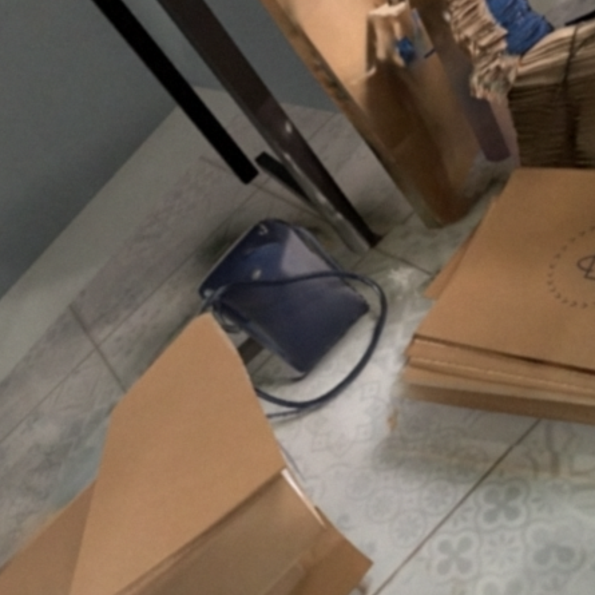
For this image, determine the depth of the dark blue handbag at (x=304, y=325). Answer in a sentence. Relative to the camera, the dark blue handbag at (x=304, y=325) sits at a depth of 124.9 centimeters.
Camera-to-point (x=294, y=564) range? Answer in a sentence. The camera sees point (x=294, y=564) at a depth of 94.6 centimeters.
I want to know how far point (x=590, y=338) is from the camera. Answer in a sentence. Point (x=590, y=338) is at a depth of 88.2 centimeters.
Distance of point (x=417, y=341) from the lens? Answer in a sentence. Point (x=417, y=341) is at a depth of 104.1 centimeters.
Looking at this photo, what's the depth of point (x=197, y=554)? Answer in a sentence. From where the picture was taken, point (x=197, y=554) is about 88.9 centimeters away.
Depth comparison between point (x=379, y=137) and point (x=421, y=326): which is farther? Answer in a sentence. Between point (x=379, y=137) and point (x=421, y=326), the object deeper in the scene is point (x=379, y=137).
What is the distance between the dark blue handbag at (x=304, y=325) and point (x=417, y=341), measured point to point? Answer in a sentence. The Euclidean distance from the dark blue handbag at (x=304, y=325) to point (x=417, y=341) measures 25.6 centimeters.
